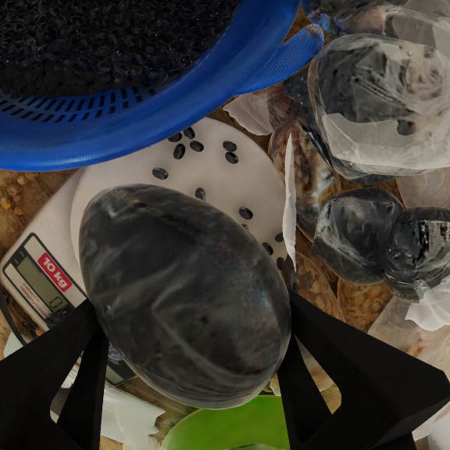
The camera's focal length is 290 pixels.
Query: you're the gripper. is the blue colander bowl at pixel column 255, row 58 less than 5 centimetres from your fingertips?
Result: No
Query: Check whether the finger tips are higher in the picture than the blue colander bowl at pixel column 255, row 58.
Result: No
